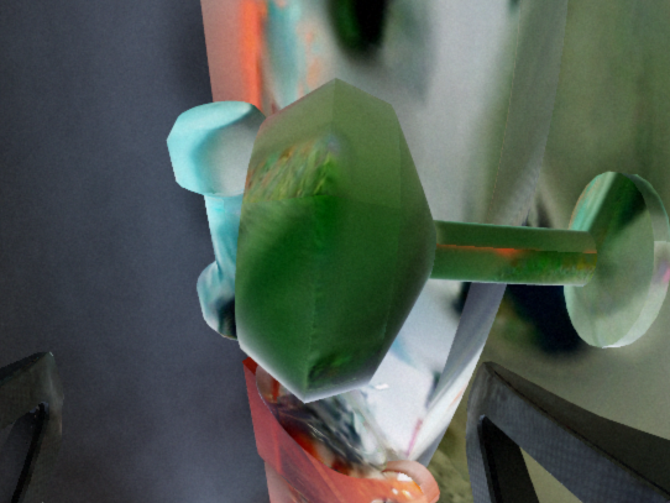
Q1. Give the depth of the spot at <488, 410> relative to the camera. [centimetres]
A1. Looks like 9.0cm.

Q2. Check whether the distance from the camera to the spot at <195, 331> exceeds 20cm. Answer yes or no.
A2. Yes

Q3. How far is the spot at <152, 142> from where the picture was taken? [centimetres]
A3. Maybe 33.2cm.

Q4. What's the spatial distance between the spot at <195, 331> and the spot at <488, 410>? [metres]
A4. Straight line: 0.429m.

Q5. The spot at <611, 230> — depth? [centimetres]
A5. Roughly 19.8cm from the viewpoint.

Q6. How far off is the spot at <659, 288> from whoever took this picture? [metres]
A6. It's roughly 0.176m from the lens.

